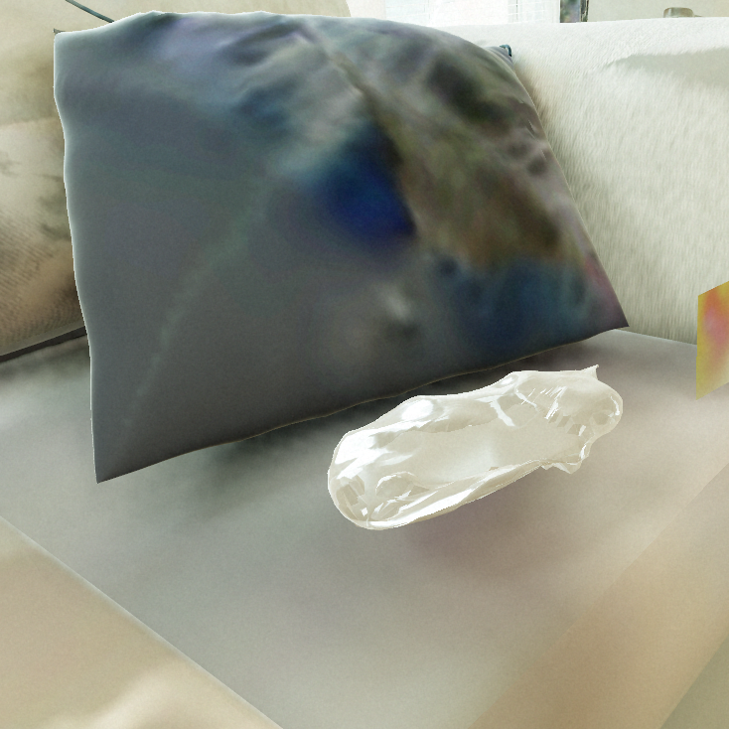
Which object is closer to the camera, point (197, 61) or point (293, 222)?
point (293, 222)

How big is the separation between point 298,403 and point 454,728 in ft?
0.794

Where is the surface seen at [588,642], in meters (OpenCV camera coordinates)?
(0.116, 0.144, 0.442)

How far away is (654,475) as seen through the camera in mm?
548

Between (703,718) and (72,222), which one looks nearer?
(72,222)

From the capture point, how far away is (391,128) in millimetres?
680

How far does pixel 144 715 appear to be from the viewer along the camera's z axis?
38.4 centimetres

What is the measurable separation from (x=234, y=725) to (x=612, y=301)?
463 mm

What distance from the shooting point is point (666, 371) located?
68.5 centimetres

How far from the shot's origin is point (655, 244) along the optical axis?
766 mm

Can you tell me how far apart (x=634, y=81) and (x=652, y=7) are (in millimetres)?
1823

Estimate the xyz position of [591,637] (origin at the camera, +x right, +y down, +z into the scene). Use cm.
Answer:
(11.8, 14.2, 44.5)

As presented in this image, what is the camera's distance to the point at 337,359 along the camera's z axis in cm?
57.3

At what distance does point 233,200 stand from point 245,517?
0.718 feet

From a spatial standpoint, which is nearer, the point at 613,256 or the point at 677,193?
the point at 677,193

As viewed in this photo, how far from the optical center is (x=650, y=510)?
20.34 inches

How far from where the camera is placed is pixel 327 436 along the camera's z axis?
24.02 inches
